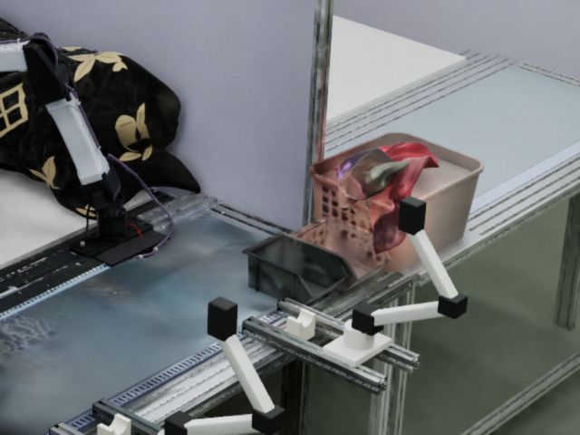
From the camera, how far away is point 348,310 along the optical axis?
3.67m

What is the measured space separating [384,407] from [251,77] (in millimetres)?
777

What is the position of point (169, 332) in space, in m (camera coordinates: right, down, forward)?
(-0.235, 0.225, 3.539)

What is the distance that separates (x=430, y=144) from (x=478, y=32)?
3.707ft

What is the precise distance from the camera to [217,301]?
2880 millimetres

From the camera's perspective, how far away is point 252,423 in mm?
2894

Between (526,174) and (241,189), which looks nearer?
(241,189)

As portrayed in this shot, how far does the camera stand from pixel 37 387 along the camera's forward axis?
10.933 feet

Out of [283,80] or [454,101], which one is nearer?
[283,80]

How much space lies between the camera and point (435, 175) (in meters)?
3.93

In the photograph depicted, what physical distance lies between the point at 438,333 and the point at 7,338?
1.92 metres

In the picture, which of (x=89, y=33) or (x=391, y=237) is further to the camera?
(x=89, y=33)

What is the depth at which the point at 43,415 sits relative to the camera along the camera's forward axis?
3248 mm

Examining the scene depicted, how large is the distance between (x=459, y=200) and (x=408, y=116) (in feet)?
2.43

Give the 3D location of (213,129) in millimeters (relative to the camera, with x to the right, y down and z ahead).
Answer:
(-171, -197, 4032)

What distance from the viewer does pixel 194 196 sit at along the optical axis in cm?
410.1

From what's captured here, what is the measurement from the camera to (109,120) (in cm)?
399.2
